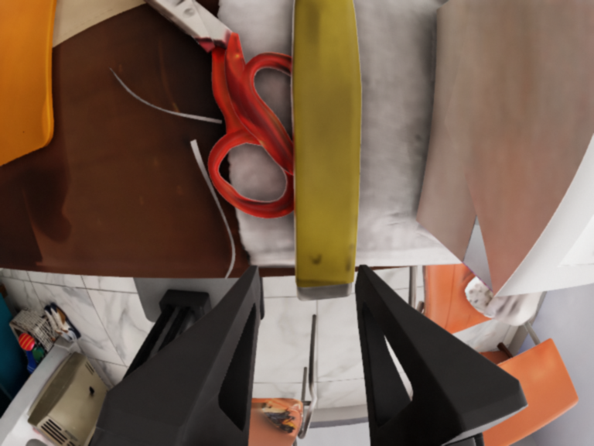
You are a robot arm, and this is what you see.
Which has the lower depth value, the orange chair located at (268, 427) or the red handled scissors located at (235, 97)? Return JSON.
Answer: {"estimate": "red handled scissors"}
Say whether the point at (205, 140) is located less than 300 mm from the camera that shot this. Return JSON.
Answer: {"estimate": true}
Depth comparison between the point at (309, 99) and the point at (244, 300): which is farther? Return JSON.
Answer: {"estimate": "point at (309, 99)"}
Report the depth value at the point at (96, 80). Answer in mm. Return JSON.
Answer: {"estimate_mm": 110}
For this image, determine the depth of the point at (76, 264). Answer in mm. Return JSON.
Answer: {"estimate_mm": 152}
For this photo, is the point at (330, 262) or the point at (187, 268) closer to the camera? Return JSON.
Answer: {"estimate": "point at (330, 262)"}
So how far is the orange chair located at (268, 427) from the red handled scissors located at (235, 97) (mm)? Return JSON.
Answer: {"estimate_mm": 949}
